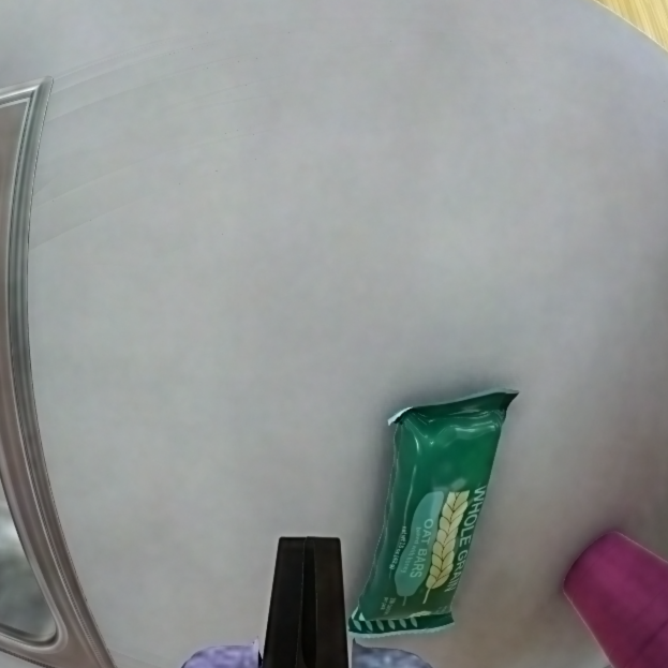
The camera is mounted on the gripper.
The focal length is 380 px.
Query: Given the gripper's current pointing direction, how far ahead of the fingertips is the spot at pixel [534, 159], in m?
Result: The spot at pixel [534, 159] is 0.089m ahead.
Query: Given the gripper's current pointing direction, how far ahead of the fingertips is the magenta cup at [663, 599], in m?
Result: The magenta cup at [663, 599] is 0.025m ahead.
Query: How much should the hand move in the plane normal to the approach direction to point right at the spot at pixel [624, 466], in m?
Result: It's 0.190m right and 0.048m down in the gripper's frame.
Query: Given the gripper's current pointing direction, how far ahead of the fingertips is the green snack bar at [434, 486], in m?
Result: The green snack bar at [434, 486] is 0.059m ahead.
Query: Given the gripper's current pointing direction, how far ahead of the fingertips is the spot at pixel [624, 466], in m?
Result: The spot at pixel [624, 466] is 0.099m ahead.
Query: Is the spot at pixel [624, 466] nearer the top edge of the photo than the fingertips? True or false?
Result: True.
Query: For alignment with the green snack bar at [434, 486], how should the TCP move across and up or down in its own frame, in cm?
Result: Shift 4.5cm right and 1.7cm down.
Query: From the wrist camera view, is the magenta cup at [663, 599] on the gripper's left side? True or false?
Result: False
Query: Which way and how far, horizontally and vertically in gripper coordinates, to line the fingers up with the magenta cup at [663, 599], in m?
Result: Move the gripper 0.185m right and 0.096m down.
